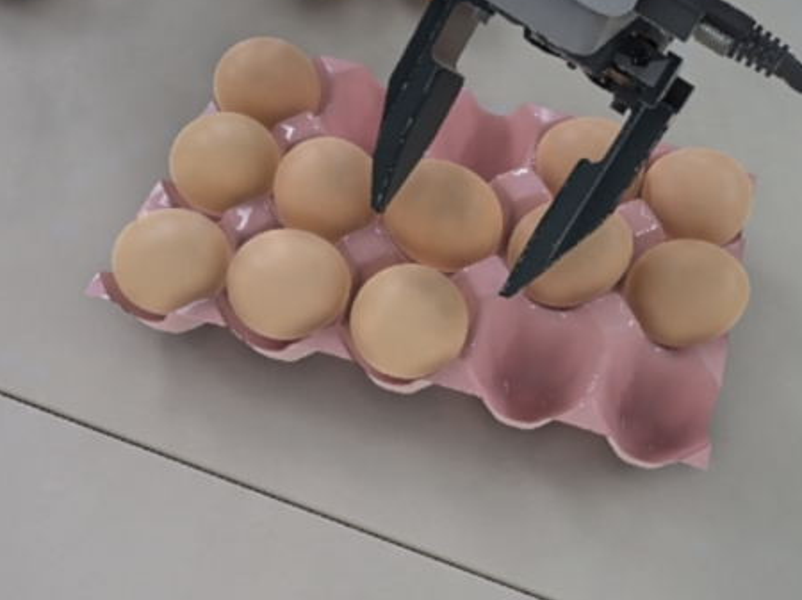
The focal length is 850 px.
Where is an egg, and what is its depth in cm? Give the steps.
Location: (394, 330)
Edge pixels: (356, 347), (461, 295)
Apparent span = sqrt((461 - 356)^2 + (347 - 295)^2) = 117 px
Actual span: about 4.2 cm
Distance from the camera = focal length * actual span / apparent span = 850 * 4.2 / 117 = 30.5 cm
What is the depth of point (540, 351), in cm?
34.2
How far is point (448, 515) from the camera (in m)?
0.321
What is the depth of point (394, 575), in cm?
30.9
